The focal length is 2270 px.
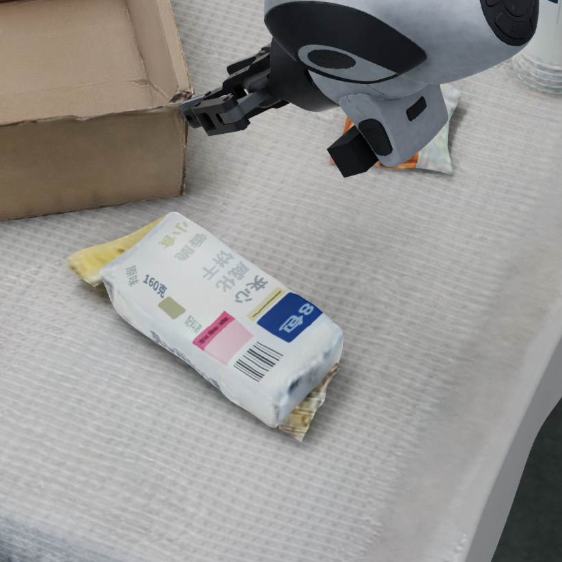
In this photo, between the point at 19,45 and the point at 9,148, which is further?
the point at 19,45

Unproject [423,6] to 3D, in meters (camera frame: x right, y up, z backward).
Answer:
(0.093, 0.178, -1.473)

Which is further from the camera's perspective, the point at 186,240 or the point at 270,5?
the point at 186,240

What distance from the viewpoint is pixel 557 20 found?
1.911 meters

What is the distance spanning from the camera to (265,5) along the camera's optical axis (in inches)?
58.79

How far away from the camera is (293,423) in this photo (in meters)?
1.725

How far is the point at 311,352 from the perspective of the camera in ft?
5.652

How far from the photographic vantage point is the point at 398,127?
1.614m

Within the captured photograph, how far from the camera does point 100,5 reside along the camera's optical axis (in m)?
2.013

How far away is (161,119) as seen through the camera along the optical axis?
5.905 ft

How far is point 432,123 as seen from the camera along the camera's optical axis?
164.1 centimetres

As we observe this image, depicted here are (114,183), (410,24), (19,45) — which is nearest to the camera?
(410,24)

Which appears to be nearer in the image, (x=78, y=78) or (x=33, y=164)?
(x=33, y=164)

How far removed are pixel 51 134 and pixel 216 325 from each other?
204 mm

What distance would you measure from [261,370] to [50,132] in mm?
258

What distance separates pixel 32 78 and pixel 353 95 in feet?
1.463

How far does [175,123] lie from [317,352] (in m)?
0.227

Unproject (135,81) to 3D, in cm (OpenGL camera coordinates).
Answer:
(-12.5, 17.2, -195.7)

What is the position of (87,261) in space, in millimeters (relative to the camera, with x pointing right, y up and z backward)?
(-153, 16, -1800)

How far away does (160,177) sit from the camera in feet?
6.089

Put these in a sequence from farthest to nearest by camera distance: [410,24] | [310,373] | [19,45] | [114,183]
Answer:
[19,45] → [114,183] → [310,373] → [410,24]

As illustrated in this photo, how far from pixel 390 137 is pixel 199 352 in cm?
24.1

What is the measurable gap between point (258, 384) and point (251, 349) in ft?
0.102
